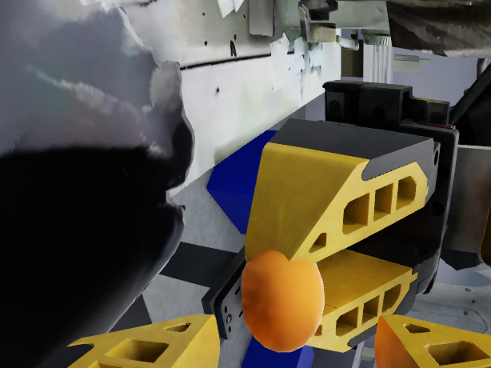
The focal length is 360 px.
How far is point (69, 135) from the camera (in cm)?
17.0
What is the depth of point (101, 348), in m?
0.06
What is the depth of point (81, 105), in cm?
17.7
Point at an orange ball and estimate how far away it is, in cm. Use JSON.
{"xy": [289, 308], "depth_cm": 8.9}
